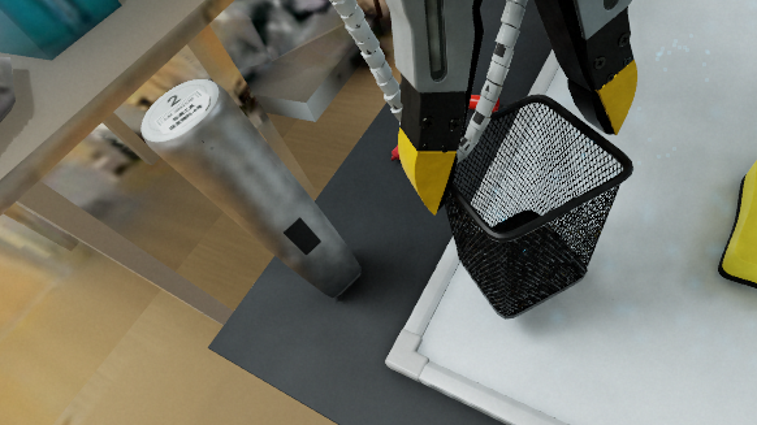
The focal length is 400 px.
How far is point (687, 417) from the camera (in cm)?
25.9
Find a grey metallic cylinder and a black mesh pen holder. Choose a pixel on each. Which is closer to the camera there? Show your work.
Grey metallic cylinder: pixel (202, 137), depth ≈ 20.3 cm
Black mesh pen holder: pixel (478, 247), depth ≈ 22.8 cm
Comparison: 20.3 < 22.8
Closer to the camera: grey metallic cylinder
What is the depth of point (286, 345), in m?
0.358
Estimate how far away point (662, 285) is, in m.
0.307
